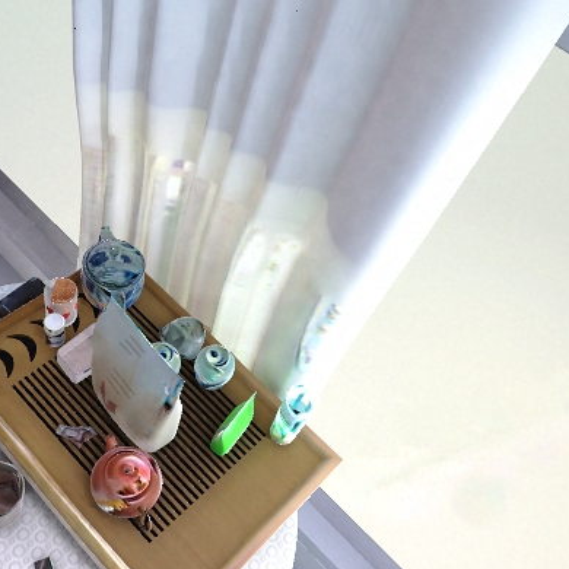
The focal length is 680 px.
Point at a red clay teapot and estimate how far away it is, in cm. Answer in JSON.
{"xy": [151, 495], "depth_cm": 82.6}
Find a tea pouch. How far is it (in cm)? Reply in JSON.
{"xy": [117, 347], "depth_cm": 82.0}
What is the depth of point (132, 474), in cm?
81.8
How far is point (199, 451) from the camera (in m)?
0.912
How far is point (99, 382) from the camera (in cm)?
87.8
